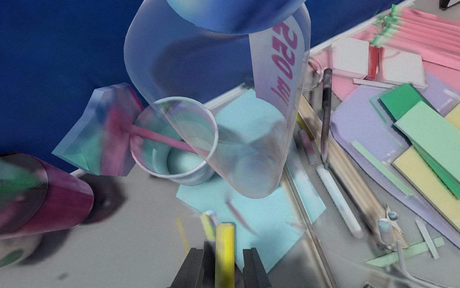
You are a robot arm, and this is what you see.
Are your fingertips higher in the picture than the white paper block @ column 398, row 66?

no

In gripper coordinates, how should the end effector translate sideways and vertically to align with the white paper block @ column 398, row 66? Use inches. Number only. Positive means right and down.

(9.5, -8.4)

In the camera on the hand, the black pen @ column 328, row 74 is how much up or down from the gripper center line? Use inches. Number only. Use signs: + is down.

-7.9

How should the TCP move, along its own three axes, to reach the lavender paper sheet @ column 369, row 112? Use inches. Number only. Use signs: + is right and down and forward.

(7.4, -5.8, 3.1)

